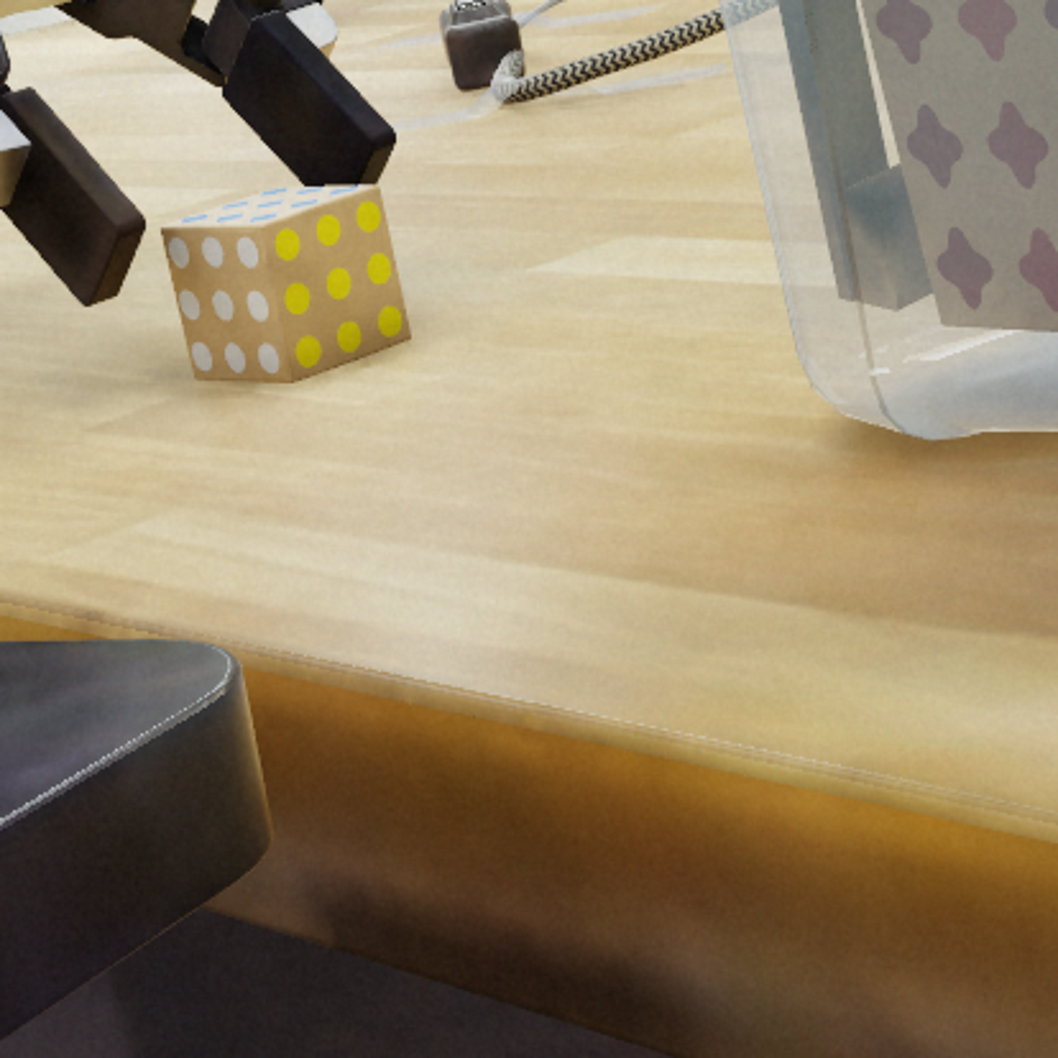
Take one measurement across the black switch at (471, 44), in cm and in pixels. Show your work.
Physical span ≈ 2.1 cm
Edge pixels: (445, 51), (520, 32)
Span in the image = √((520 − 445)² + (51 − 32)²) = 77 px
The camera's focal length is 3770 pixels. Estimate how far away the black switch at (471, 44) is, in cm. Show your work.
Distance = focal length × physical span / span in the image = 3770 × 2.1 / 77 = 102.8 cm
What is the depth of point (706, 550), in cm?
51.9
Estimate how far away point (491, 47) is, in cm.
100.8
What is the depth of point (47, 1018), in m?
1.290
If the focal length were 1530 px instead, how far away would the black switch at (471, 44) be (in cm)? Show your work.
Distance = focal length × physical span / span in the image = 1530 × 2.1 / 77 = 41.7 cm
